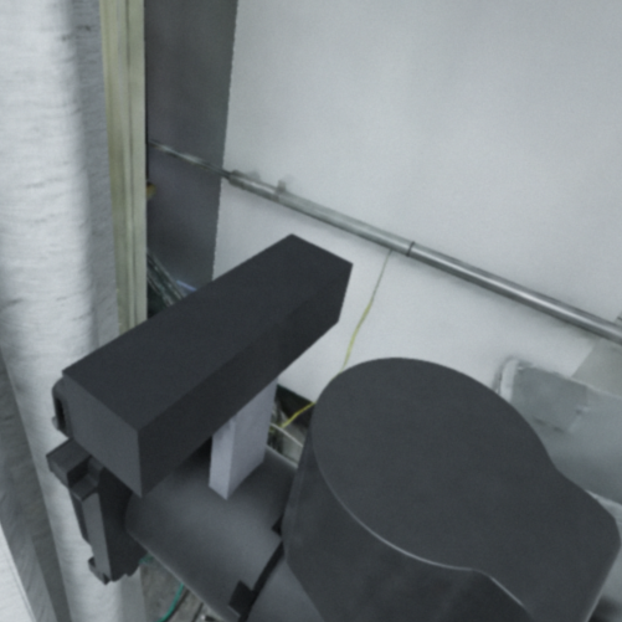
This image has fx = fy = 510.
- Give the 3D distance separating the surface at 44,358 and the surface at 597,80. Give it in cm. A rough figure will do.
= 109
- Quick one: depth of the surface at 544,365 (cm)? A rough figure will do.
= 133
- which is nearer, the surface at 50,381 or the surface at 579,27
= surface at 50,381
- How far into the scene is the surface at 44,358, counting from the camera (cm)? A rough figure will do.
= 20
